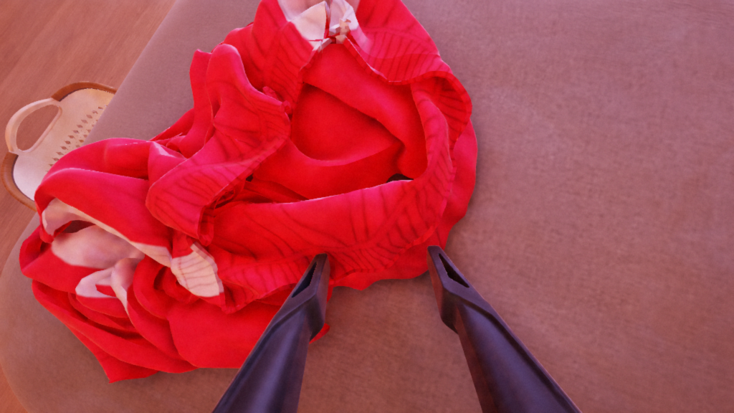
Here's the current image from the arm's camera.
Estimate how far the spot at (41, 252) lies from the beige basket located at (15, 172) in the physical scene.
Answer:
55.1 cm.
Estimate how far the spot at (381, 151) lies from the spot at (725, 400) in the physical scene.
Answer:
17.1 cm.
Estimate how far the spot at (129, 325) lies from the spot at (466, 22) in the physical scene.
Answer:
23.2 cm.
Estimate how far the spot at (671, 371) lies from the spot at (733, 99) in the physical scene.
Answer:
13.4 cm.
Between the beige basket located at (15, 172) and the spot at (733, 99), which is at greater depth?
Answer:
The beige basket located at (15, 172).
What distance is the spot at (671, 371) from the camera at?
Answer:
10.2 cm.
